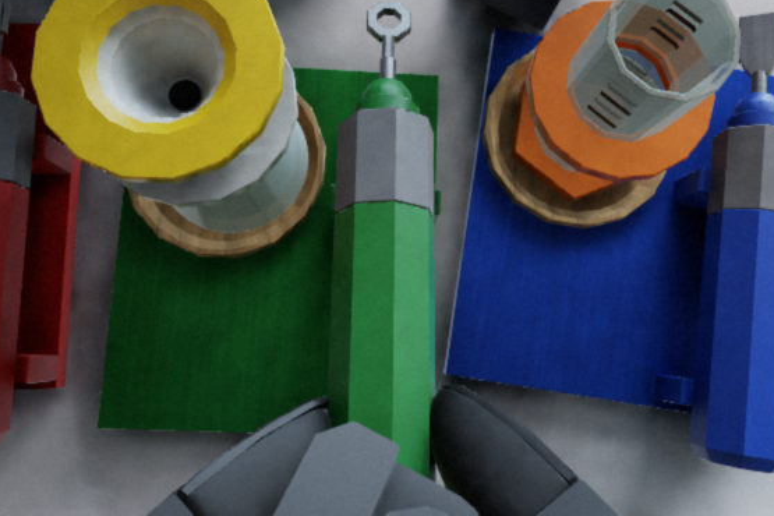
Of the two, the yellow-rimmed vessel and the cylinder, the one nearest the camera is the yellow-rimmed vessel.
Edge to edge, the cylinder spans 1.6 in.
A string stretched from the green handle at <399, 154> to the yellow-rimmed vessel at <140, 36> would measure 2.0 in.
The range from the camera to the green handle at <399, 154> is 5.4 in.
